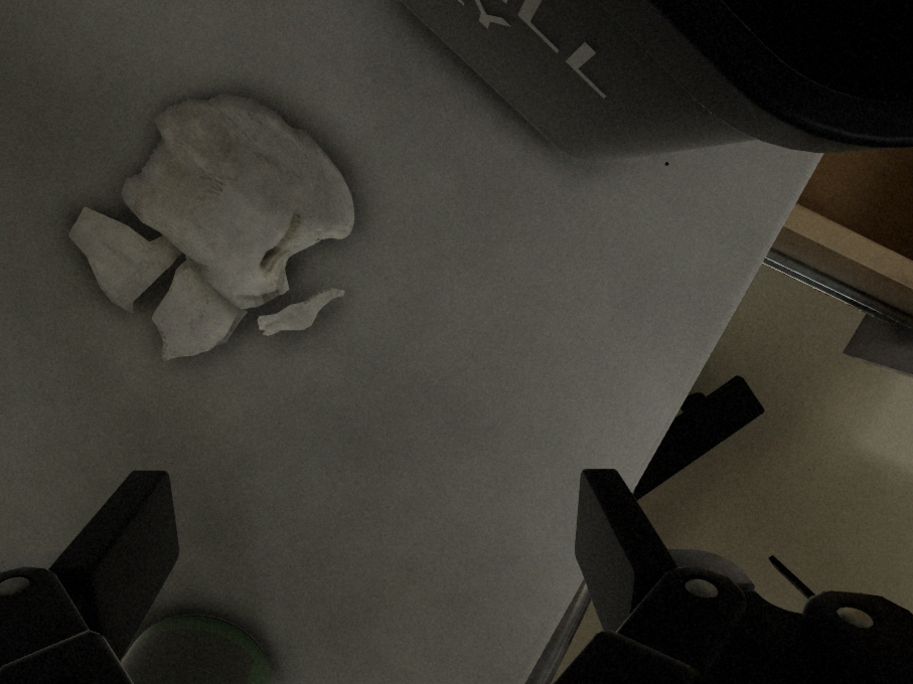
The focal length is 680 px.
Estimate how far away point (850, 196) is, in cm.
41.4
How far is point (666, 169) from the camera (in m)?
0.25
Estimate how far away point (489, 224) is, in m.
0.26
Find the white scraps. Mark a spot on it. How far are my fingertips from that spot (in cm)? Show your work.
Where the fingertips would meet: at (378, 483), depth ≈ 15.6 cm
White scraps: at (215, 181), depth ≈ 23.5 cm
Forward = object depth - fingertip depth = 23.5 - 15.6 = 7.9 cm
Right of the fingertips ≈ -6.0 cm
Down from the fingertips ≈ -9.3 cm
Total distance = sqrt(forward^2 + right^2 + down^2) = sqrt(7.9^2 + (-6.0)^2 + (-9.3)^2) = 13.6 cm
